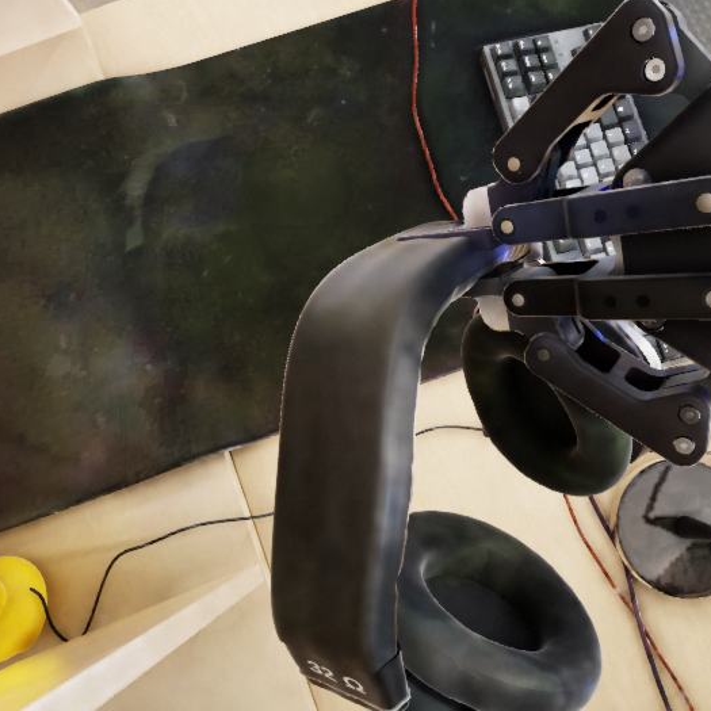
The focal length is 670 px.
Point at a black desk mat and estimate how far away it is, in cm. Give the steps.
Pixel: (118, 260)
Edges: (142, 74), (245, 445)
Apparent size = √((245 − 142)² + (445 − 74)²) = 385 px
Real size ≈ 40.1 cm
Distance = focal length × real size ÷ apparent size = 670 × 40.1 ÷ 385 = 69.8 cm
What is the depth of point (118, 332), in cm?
62.8
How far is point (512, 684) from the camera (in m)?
0.230
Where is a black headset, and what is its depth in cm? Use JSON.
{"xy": [343, 417], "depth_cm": 18.1}
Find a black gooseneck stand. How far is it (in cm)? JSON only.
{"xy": [687, 507], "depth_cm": 59.2}
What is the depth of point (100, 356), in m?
0.626
